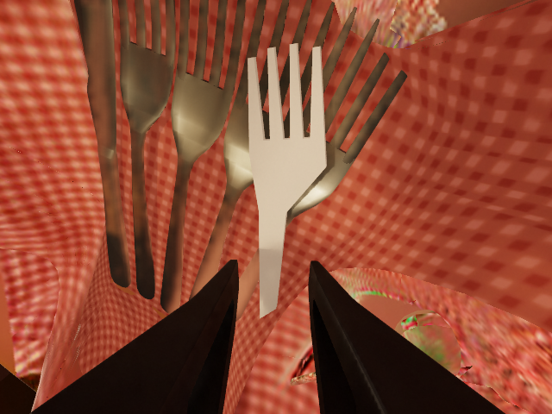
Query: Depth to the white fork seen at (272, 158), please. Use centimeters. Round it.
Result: approximately 10 cm
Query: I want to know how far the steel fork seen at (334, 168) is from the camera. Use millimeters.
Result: approximately 107 mm
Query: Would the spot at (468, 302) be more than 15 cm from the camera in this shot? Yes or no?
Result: no
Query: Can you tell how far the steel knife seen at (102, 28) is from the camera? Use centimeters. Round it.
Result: approximately 11 cm
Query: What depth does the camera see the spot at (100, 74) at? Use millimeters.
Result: approximately 121 mm
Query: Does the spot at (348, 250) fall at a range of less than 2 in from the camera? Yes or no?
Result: no
